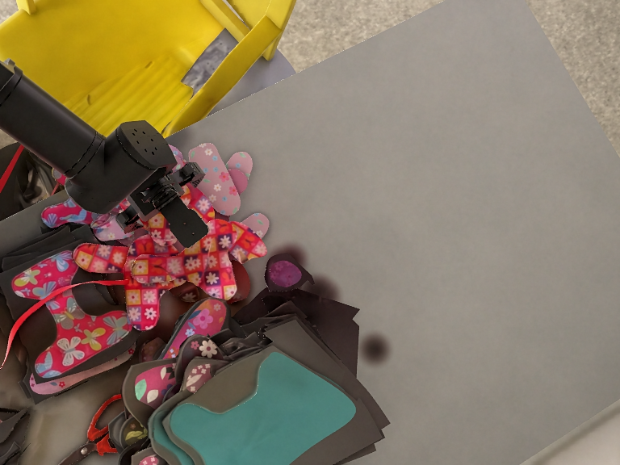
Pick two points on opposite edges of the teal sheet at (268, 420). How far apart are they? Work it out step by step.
Physical span ≈ 26.4 cm
Edges: (192, 459), (338, 386)
Span in pixels = √((338 − 192)² + (459 − 386)²) = 163 px
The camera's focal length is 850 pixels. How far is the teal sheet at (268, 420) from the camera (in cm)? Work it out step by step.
Depth = focal length × physical span ÷ span in pixels = 850 × 26.4 ÷ 163 = 137.7 cm
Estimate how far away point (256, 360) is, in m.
1.37
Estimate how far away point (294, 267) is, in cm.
153.9
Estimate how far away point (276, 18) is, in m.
1.75
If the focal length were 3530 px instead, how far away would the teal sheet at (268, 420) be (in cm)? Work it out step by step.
Depth = focal length × physical span ÷ span in pixels = 3530 × 26.4 ÷ 163 = 571.7 cm
